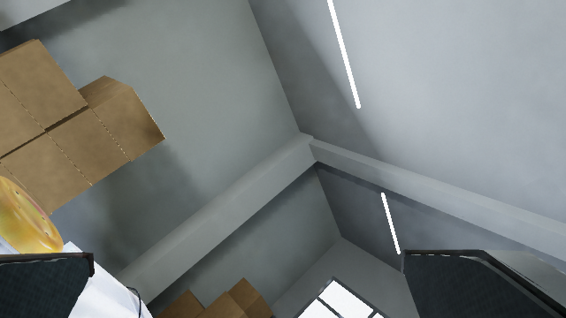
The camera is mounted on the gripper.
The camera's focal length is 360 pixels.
- Compare the depth of the spot at pixel (4, 232) and the spot at pixel (420, 300). Which is farther? Return JSON.
- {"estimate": "spot at pixel (4, 232)"}
- What is the distance between the camera and the spot at pixel (30, 280)? (Unit: cm) Return JSON.
- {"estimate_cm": 6.1}
- So how far away from us is the spot at pixel (413, 291) in this picture? (Unit: cm) Return JSON.
- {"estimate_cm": 7.5}
- Where along the depth axis is the spot at pixel (412, 267), counting from the camera? (Unit: cm) Return JSON.
- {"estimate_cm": 7.6}
